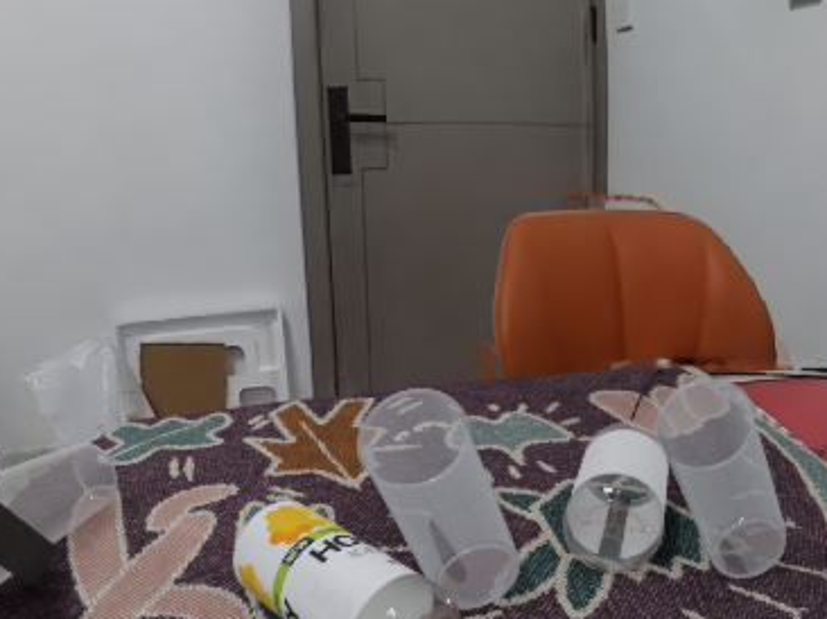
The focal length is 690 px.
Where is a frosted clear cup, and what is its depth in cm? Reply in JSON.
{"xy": [416, 475], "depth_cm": 39.4}
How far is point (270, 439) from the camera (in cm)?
57.4
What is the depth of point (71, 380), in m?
1.619
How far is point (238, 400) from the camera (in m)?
1.790
